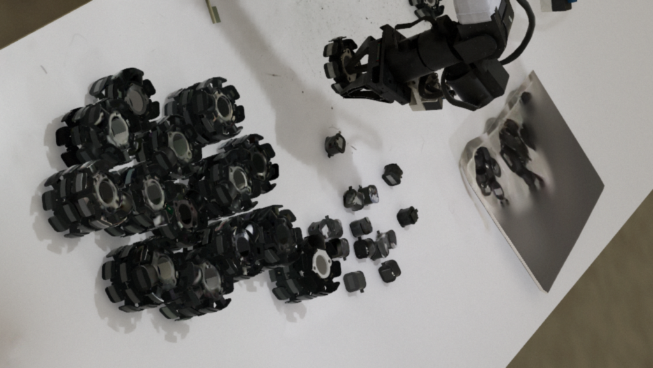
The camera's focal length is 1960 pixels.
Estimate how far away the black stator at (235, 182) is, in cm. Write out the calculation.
Physical size ≈ 8.8 cm
Edges: (230, 150), (240, 212)
Size in the image = √((240 - 230)² + (212 - 150)²) = 63 px
Distance = focal length · physical size / size in the image = 1960 · 8.8 / 63 = 273.8 cm
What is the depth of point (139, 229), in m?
2.47
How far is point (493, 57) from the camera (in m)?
2.65
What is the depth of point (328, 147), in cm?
294.3
